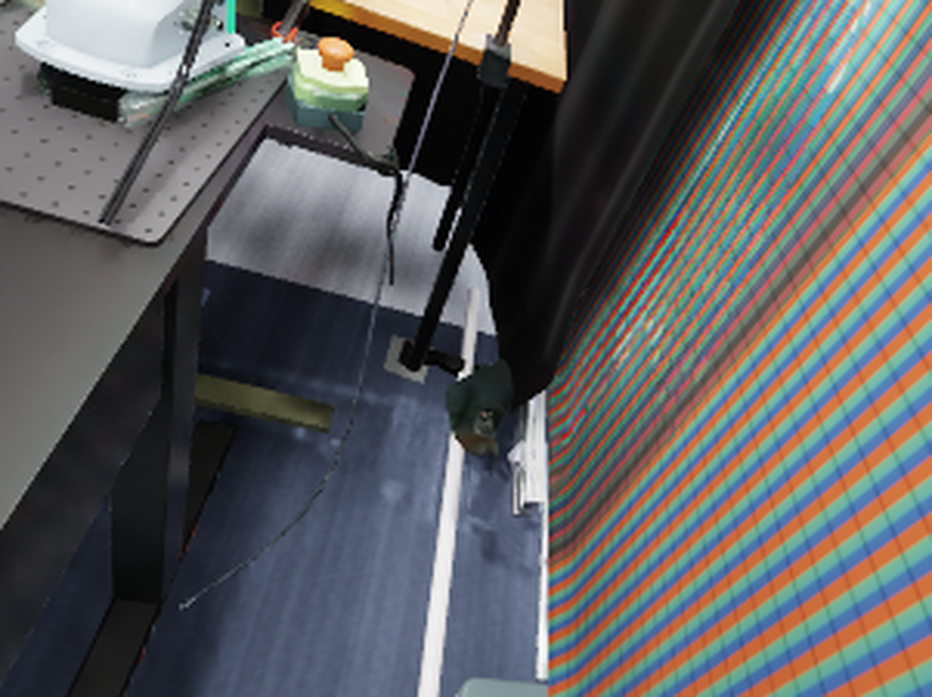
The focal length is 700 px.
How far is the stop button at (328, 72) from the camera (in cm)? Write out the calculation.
Actual size ≈ 10.8 cm
Endpoints: (322, 130), (332, 37)
Size in pixels = √((332 − 322)² + (130 − 37)²) = 94 px
Distance = focal length × actual size / size in pixels = 700 × 10.8 / 94 = 80.4 cm
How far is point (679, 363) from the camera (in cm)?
106.1
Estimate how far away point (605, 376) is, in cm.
132.2
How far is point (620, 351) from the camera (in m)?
1.29
